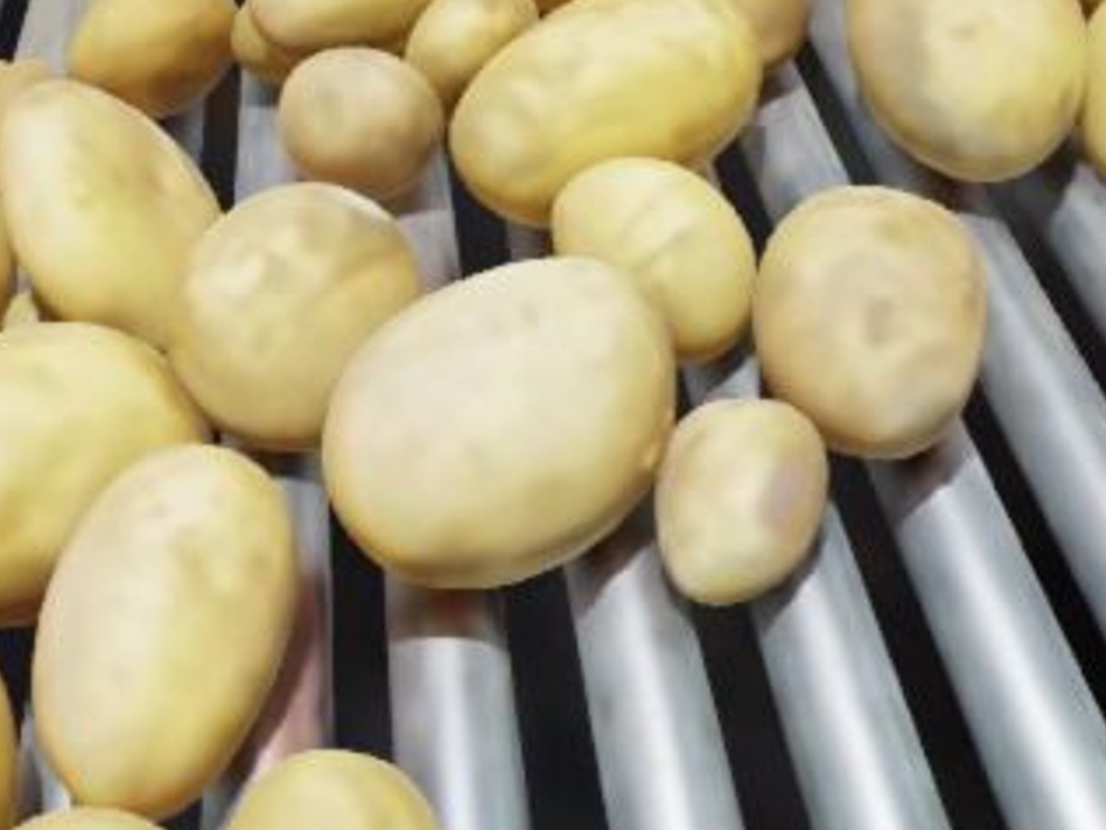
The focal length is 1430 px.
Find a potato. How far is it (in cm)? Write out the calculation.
Location: (715, 478)
Edge pixels: (742, 399), (742, 598)
Size in the image = 598 - 399 = 199 px
True size ~ 3.5 cm
Depth = focal length * true size / size in the image = 1430 * 3.5 / 199 = 25.2 cm
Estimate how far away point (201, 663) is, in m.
0.210
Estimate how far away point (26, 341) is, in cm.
24.1
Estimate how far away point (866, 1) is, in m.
0.318
